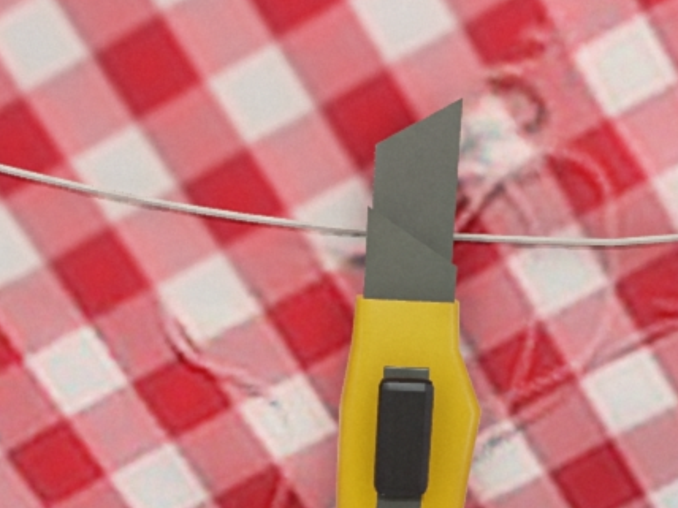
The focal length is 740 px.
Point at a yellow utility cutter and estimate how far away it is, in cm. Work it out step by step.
Position in the image: (409, 257)
Endpoints: (337, 458), (471, 465)
Span in pixels = sqrt((471 - 337)^2 + (465 - 458)^2) = 134 px
True span: about 3.0 cm
Depth = focal length * true span / span in pixels = 740 * 3.0 / 134 = 16.6 cm
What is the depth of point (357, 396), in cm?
16.0
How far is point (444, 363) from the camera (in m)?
0.160
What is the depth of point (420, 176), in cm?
15.8
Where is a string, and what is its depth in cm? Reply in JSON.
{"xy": [609, 242], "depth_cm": 16.7}
